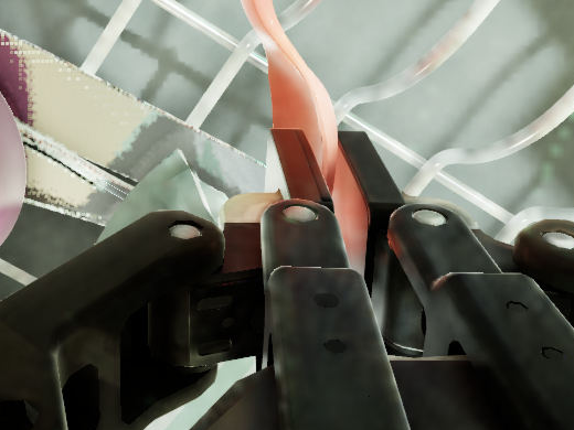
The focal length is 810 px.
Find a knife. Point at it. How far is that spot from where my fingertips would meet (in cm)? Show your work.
Where the fingertips would meet: at (314, 170), depth ≈ 17.2 cm
Knife: at (80, 184), depth ≈ 21.0 cm
Ahead = object depth - fingertip depth = 21.0 - 17.2 = 3.8 cm
Right of the fingertips ≈ -5.4 cm
Down from the fingertips ≈ 0.6 cm
Total distance = sqrt(ahead^2 + right^2 + down^2) = sqrt(3.8^2 + (-5.4)^2 + 0.6^2) = 6.6 cm
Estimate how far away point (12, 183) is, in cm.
19.8
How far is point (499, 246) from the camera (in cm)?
13.0
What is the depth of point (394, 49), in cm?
24.2
